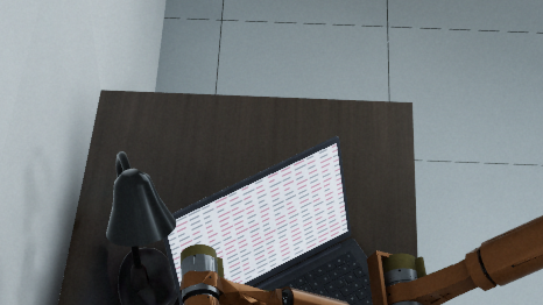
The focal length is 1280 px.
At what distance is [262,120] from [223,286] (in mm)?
696

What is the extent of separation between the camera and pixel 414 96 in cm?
333.0

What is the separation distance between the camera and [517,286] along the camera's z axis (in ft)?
9.791

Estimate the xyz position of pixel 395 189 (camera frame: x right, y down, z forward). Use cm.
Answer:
(21.6, 6.4, 223.1)

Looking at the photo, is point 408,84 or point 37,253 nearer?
point 37,253

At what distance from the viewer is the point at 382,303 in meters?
1.809

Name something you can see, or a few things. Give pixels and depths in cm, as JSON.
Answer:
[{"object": "black desk lamp", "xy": [153, 217], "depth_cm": 169.6}]

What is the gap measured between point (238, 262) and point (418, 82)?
4.733 feet

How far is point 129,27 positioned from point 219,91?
61.5cm

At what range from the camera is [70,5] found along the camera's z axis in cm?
201.6

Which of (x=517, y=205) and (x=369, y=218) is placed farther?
(x=517, y=205)

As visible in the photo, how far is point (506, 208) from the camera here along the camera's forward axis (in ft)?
10.229

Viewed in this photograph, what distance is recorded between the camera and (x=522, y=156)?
3216 millimetres

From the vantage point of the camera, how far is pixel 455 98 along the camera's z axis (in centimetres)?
332.7

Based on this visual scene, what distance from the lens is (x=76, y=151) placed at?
2.152 metres

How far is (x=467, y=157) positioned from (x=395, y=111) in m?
0.918

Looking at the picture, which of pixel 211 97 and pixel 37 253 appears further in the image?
pixel 211 97

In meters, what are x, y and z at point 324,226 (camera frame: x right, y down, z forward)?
(0.087, 0.121, 2.093)
